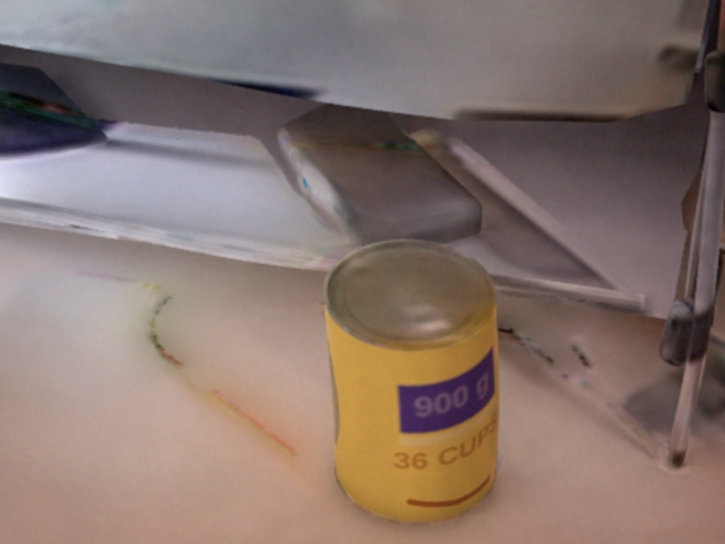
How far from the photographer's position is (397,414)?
43.39 inches

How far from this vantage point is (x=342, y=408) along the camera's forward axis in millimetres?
1131

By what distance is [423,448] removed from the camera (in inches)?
43.86

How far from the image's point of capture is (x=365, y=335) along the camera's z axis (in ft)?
3.56

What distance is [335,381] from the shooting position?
112.9cm

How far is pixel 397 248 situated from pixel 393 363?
0.09m

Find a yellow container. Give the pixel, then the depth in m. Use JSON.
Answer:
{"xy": [400, 382], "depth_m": 1.090}

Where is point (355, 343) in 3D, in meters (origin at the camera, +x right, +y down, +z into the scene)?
(-0.004, 0.039, 1.089)

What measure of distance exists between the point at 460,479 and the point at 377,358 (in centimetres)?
10.0

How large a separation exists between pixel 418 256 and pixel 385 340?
3.05 inches

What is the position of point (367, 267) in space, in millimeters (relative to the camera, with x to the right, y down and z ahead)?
(3, -3, 1135)

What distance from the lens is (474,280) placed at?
1.13 metres

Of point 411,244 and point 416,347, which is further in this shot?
point 411,244

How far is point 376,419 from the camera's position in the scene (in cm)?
111.0

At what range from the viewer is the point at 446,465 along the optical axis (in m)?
1.12

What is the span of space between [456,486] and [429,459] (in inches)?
1.20
